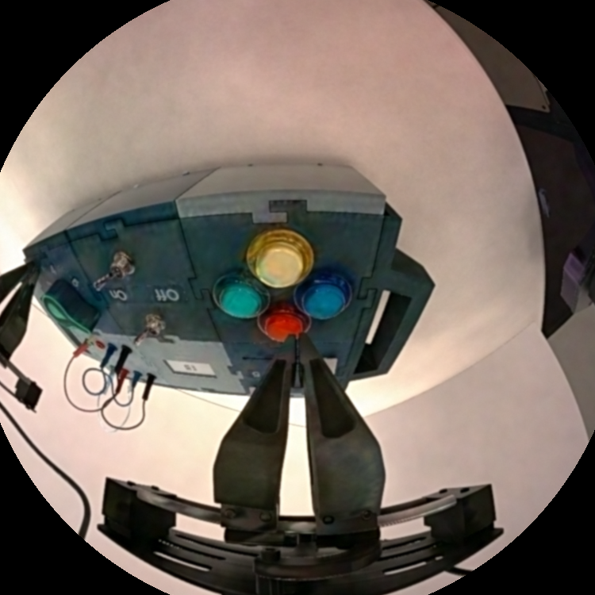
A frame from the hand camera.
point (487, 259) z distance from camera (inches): 7.9
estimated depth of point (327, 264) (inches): 4.5
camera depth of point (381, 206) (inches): 3.6
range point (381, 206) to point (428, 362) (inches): 14.7
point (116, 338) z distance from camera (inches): 6.6
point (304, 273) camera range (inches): 4.5
